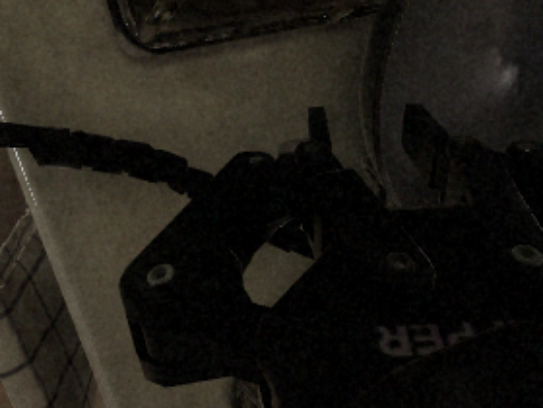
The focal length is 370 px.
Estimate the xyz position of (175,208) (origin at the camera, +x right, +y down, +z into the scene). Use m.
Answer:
(-0.044, -0.003, 0.192)

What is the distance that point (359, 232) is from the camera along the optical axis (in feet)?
0.27

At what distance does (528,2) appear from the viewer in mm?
211

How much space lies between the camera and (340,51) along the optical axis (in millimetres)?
204

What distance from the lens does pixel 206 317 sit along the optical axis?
0.273 feet

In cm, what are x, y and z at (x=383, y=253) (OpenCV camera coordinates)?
(2.3, 0.8, 7.6)

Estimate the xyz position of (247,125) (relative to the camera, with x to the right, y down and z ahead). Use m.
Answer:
(-0.011, -0.045, 0.195)

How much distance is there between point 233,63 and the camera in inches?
7.15

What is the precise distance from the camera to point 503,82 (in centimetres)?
24.3

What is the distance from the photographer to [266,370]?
0.07m

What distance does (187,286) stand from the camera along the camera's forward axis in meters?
0.08

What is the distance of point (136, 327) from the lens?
92mm
